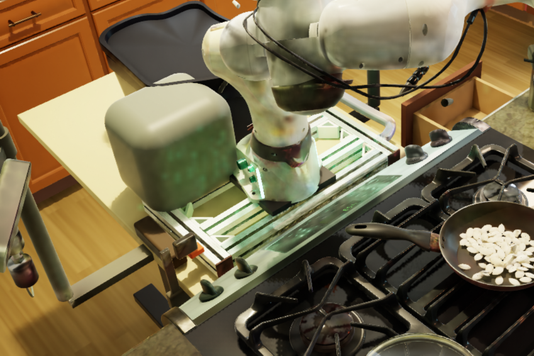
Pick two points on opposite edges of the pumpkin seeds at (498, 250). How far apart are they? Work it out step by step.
Real size ≈ 11.2 cm
Edges: (459, 244), (527, 255)
Size in the image = √((527 − 459)² + (255 − 244)²) = 69 px
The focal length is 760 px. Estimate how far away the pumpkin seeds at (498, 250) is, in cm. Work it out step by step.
Distance from the camera = focal length × real size ÷ size in the image = 760 × 11.2 ÷ 69 = 123.4 cm
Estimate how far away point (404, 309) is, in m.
1.236
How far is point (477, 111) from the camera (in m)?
1.994
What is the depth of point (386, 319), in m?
1.258
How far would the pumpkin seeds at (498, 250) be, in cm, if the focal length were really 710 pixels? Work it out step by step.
Distance from the camera = focal length × real size ÷ size in the image = 710 × 11.2 ÷ 69 = 115.2 cm
